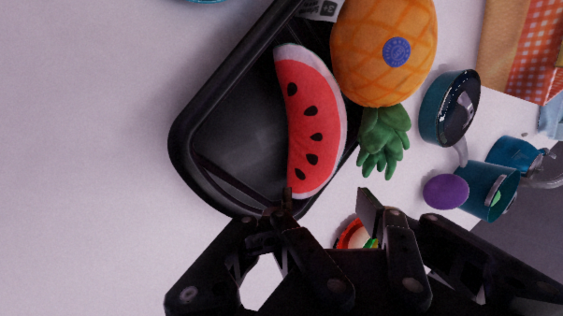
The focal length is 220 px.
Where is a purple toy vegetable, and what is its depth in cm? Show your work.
Location: (456, 193)
Edge pixels: (446, 174), (446, 210)
Apparent span = 210 - 174 = 36 px
Actual span ≈ 6.4 cm
Distance = focal length × actual span / apparent span = 220 × 6.4 / 36 = 39.1 cm
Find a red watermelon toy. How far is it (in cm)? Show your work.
Location: (310, 169)
Edge pixels: (306, 48), (320, 189)
Apparent span = √((320 - 306)² + (189 - 48)²) = 142 px
Actual span ≈ 11.7 cm
Distance = focal length × actual span / apparent span = 220 × 11.7 / 142 = 18.1 cm
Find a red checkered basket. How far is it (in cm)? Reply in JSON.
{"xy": [526, 3], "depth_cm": 27.4}
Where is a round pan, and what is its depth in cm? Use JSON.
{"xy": [453, 127], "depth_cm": 32.0}
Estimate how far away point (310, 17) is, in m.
0.172
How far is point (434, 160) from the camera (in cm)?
39.7
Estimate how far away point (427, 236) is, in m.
0.116
